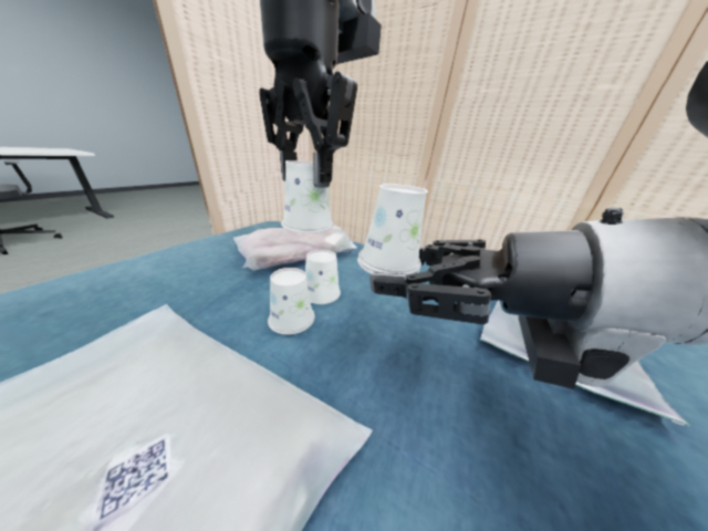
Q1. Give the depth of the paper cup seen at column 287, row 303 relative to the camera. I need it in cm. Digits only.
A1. 30.2

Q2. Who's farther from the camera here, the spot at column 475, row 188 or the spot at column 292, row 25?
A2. spot at column 475, row 188

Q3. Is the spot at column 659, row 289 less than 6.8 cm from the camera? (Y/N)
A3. N

